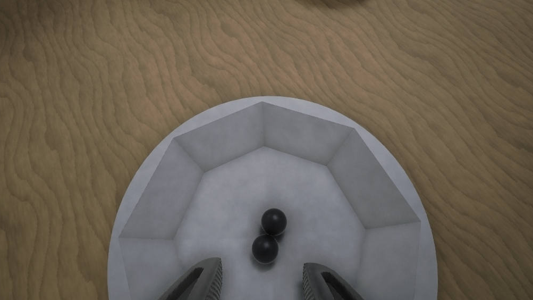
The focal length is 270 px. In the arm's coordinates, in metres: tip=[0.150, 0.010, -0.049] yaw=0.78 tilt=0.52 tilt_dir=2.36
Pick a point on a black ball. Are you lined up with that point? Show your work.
Black ball: pixel (268, 244)
Spot straight below the gripper: (261, 277)
Gap right in the image: about 0.003 m
Gap up in the image: about 0.010 m
Image right, in the arm's axes = (cos(yaw), sin(yaw)) = (cos(0.78), sin(0.78)) = (0.711, 0.703)
Image up, in the arm's axes = (-sin(yaw), cos(yaw)) = (-0.703, 0.711)
Move = gap right * image right + gap up * image up = 0.003 * (0.711, 0.703) + 0.010 * (-0.703, 0.711) = (-0.005, 0.009) m
Target = tip + move = (0.150, 0.010) + (-0.005, 0.009) = (0.145, 0.019) m
Distance to move = sqrt((-0.005)^2 + 0.009^2) = 0.010 m
Lined up (within 0.02 m)? 0.010 < 0.02, so yes
